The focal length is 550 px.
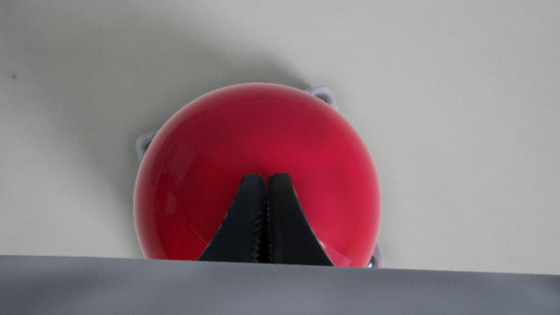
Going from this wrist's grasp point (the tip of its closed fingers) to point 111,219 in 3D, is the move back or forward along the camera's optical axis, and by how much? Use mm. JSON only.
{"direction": "forward", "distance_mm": 80}

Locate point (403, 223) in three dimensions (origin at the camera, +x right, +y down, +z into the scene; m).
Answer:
(0.055, 0.029, 0.243)

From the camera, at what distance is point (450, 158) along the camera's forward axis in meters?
0.25

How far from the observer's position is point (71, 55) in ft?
0.82

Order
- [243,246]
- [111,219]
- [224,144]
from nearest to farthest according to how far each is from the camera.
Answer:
[243,246]
[224,144]
[111,219]

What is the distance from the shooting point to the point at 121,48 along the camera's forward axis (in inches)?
9.83

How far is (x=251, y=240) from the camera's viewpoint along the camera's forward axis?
12.7cm

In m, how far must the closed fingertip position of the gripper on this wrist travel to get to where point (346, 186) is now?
0.03

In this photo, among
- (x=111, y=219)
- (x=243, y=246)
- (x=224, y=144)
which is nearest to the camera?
(x=243, y=246)

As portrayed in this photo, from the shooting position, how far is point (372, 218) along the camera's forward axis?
186mm

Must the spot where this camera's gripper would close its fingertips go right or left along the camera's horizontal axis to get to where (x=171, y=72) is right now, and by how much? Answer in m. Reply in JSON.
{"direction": "left", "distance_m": 0.046}

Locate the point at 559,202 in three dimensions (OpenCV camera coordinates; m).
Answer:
(0.125, 0.020, 0.244)

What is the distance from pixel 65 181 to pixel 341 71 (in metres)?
0.13

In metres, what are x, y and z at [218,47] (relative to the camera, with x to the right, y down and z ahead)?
(-0.028, -0.050, 0.250)

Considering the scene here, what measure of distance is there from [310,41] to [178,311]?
0.23 metres

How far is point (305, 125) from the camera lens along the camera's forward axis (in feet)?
0.58

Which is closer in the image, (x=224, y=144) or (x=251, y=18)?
(x=224, y=144)

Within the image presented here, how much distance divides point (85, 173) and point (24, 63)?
5.8 cm

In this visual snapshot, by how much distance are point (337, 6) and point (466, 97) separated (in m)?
0.07

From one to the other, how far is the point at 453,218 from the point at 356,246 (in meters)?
0.08

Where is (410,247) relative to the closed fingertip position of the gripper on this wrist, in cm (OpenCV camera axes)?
(6.2, 2.8, 7.9)

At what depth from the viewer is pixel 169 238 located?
0.17 m

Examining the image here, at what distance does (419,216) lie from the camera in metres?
0.24

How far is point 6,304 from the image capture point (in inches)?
1.19

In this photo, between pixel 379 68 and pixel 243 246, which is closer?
pixel 243 246

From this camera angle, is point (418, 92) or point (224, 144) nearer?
point (224, 144)
